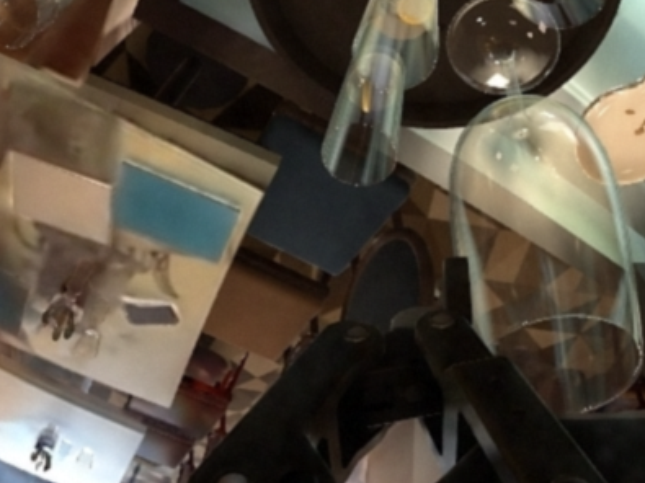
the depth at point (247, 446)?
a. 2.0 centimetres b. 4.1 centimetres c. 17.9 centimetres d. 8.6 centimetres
d. 8.6 centimetres
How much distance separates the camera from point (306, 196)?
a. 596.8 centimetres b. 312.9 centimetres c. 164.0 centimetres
c. 164.0 centimetres
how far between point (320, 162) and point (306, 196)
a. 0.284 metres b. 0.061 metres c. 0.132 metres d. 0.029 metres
c. 0.132 metres
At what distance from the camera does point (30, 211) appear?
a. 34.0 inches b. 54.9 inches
b. 54.9 inches
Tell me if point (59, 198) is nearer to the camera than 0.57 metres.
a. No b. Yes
a. No
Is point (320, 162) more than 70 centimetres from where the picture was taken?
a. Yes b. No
a. Yes
